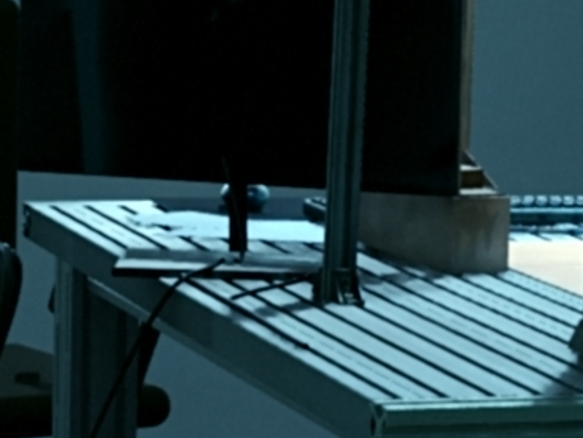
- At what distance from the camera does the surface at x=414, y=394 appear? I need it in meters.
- 3.13 meters
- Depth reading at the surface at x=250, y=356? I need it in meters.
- 3.47 meters
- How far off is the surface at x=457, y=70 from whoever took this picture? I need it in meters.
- 3.88 meters
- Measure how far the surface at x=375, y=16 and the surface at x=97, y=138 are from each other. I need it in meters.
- 0.36 meters
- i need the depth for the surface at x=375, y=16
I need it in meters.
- 3.91 meters
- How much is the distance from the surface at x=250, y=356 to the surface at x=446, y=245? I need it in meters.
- 0.51 meters
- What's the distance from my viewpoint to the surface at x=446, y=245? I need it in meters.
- 3.92 meters
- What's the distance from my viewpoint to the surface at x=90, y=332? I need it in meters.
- 4.35 meters
